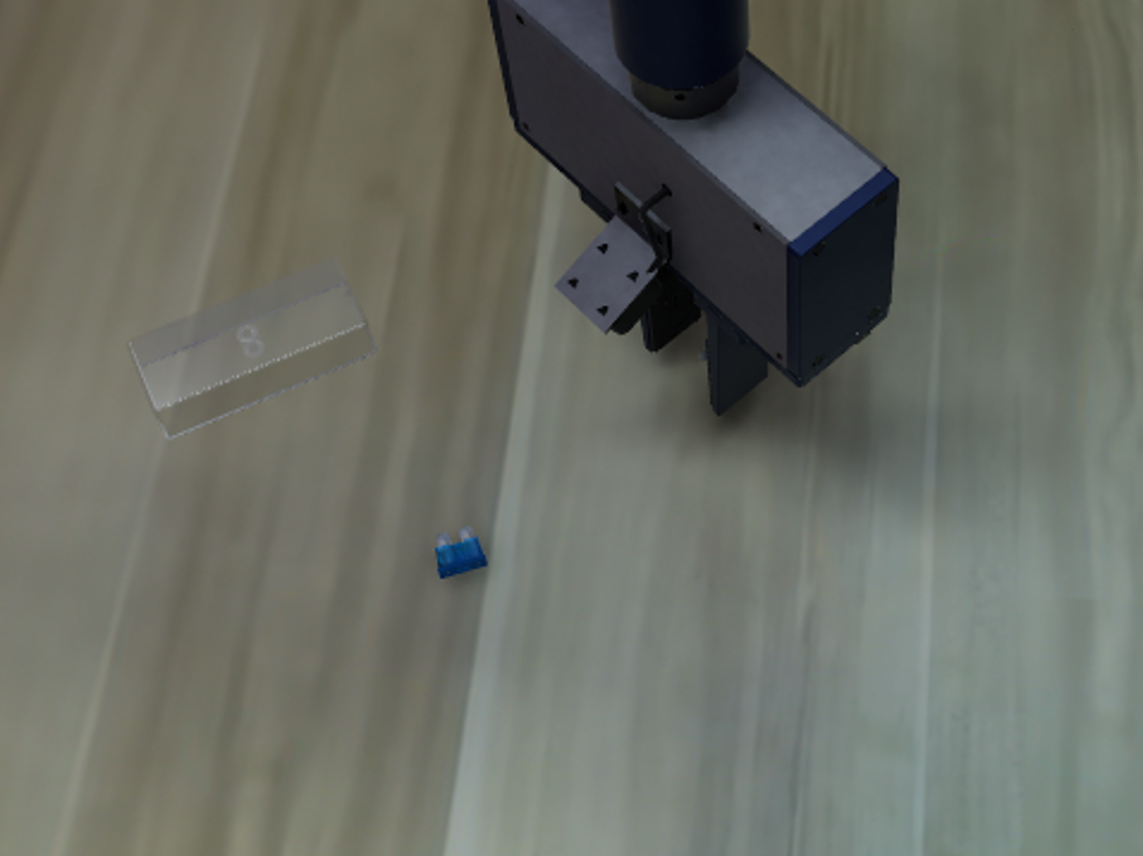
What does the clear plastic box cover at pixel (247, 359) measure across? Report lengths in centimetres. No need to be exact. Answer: Approximately 4 cm
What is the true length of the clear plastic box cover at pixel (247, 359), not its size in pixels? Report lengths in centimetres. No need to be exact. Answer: Approximately 9 cm
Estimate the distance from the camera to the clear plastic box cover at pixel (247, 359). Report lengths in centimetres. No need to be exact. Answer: Approximately 84 cm
